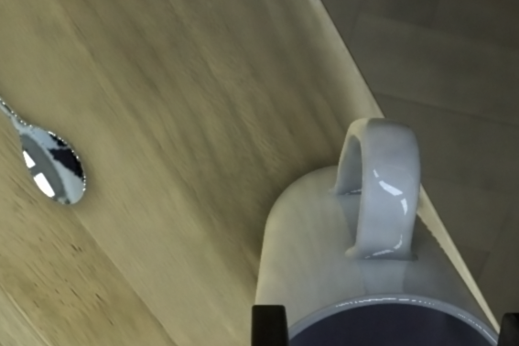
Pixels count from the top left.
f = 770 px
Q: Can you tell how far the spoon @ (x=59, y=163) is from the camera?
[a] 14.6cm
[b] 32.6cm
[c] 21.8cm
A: b
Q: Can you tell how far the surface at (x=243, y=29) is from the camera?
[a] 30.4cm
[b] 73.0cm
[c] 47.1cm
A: a
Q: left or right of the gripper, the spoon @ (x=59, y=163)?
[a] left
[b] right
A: a
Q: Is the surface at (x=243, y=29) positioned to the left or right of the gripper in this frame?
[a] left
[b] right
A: a
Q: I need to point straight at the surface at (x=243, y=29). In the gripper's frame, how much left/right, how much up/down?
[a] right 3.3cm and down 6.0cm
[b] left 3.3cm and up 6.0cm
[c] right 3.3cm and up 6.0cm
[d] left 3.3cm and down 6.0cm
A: b
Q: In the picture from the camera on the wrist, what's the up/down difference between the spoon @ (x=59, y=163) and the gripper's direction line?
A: up 0.6cm
